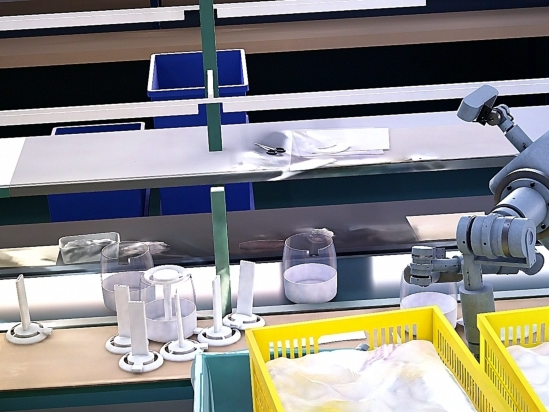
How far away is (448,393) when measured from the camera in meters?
2.925

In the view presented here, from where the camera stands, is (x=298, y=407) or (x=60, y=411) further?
(x=60, y=411)

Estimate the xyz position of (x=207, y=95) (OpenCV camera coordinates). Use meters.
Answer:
(-0.190, -0.313, 4.212)

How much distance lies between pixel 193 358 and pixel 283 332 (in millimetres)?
869

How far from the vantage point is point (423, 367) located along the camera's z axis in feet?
9.968

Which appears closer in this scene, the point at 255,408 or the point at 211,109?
the point at 255,408

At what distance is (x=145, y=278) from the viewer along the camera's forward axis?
13.285ft

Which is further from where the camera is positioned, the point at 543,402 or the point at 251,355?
the point at 251,355

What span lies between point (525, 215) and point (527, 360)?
365 mm

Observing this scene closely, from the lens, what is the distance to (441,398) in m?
2.916

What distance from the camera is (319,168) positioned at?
13.409 feet

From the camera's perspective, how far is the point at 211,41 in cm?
415.8

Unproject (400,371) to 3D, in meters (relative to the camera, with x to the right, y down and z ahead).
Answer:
(0.257, 0.337, 3.022)

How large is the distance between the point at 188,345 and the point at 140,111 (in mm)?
638

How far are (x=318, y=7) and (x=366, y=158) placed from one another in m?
0.482

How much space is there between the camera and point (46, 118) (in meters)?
3.944

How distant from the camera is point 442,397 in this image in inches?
114.96
